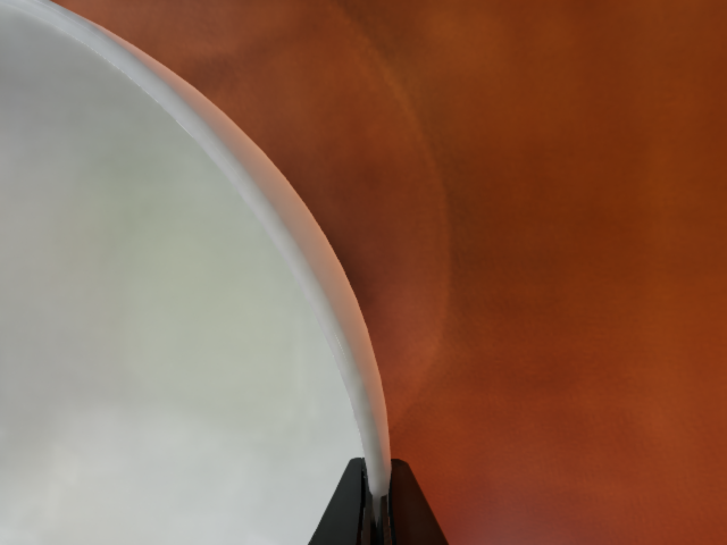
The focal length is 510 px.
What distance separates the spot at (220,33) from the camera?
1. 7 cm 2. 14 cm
2
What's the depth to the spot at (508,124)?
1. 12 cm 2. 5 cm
1
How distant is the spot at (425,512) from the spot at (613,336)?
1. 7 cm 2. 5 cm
1
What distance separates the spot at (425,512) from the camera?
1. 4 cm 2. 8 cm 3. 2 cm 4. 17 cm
2
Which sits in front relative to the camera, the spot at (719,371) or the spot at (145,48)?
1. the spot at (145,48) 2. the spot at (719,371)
2
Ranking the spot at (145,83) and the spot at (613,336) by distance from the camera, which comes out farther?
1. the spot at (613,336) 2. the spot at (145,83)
1
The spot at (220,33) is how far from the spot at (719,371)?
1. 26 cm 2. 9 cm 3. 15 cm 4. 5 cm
3
